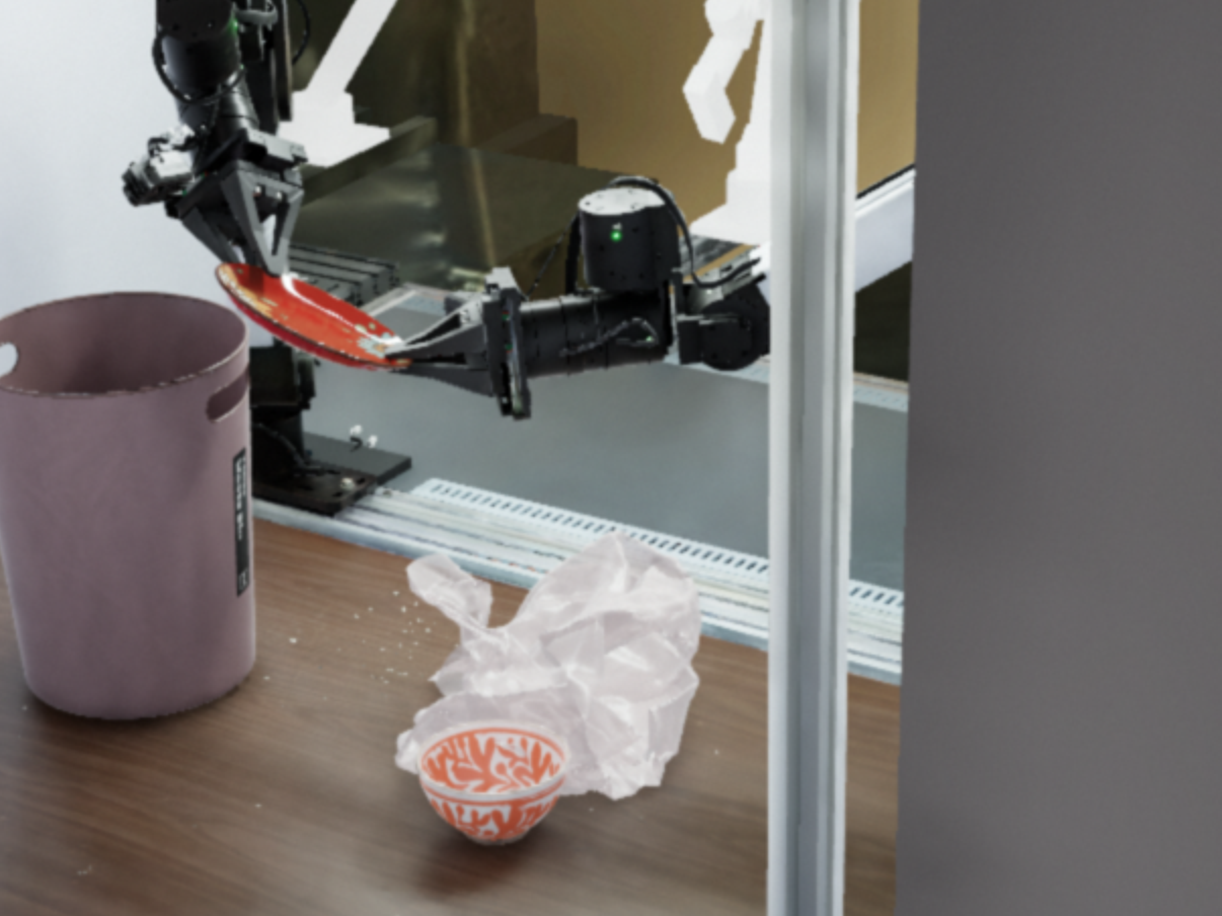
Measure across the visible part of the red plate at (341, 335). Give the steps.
True span ≈ 15.4 cm
Opposite edges: (215, 272), (404, 367)
Apparent span = √((404 - 215)² + (367 - 272)²) = 212 px
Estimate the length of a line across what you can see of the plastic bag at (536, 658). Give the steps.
True span ≈ 18.8 cm
Opposite edges: (450, 653), (690, 668)
Apparent span = √((690 - 450)² + (668 - 653)²) = 240 px
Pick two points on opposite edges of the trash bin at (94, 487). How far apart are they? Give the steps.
True span ≈ 35.2 cm
Opposite edges: (104, 291), (113, 719)
Apparent span = √((113 - 104)² + (719 - 291)²) = 428 px
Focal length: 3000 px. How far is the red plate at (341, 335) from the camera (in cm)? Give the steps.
Depth = focal length · true span / apparent span = 3000 · 15.4 / 212 = 217.9 cm
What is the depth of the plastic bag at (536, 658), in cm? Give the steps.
Depth = focal length · true span / apparent span = 3000 · 18.8 / 240 = 235.0 cm
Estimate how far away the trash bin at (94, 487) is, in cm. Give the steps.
Depth = focal length · true span / apparent span = 3000 · 35.2 / 428 = 246.7 cm
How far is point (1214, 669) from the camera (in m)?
1.346
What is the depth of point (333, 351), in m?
2.142
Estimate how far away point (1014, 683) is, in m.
1.414
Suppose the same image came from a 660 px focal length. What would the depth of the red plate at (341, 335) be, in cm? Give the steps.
Depth = focal length · true span / apparent span = 660 · 15.4 / 212 = 47.9 cm
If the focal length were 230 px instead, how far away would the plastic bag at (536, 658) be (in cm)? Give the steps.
Depth = focal length · true span / apparent span = 230 · 18.8 / 240 = 18.0 cm
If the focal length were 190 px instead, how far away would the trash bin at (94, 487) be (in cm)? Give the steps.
Depth = focal length · true span / apparent span = 190 · 35.2 / 428 = 15.6 cm
